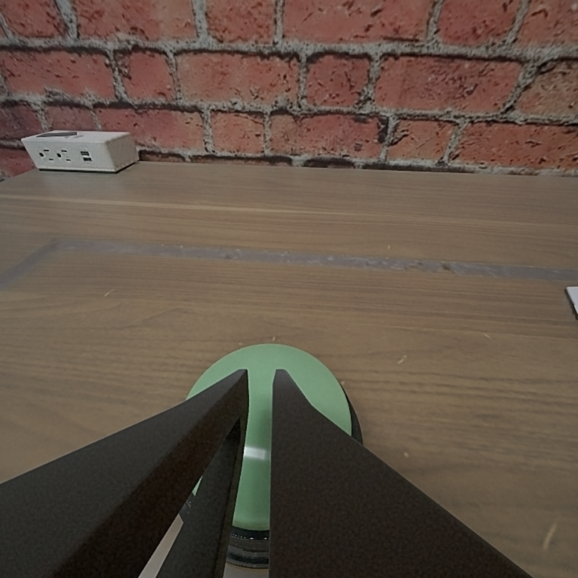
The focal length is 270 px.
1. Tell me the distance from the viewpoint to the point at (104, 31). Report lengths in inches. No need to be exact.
15
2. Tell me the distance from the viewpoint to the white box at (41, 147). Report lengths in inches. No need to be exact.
16
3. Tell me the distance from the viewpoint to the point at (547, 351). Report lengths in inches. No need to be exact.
7
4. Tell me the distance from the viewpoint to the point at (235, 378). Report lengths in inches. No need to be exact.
3
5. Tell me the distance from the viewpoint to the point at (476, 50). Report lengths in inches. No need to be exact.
13
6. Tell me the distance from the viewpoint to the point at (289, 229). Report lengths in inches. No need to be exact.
12
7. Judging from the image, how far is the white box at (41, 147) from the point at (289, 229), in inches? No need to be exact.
17
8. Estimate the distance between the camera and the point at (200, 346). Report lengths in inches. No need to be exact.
7
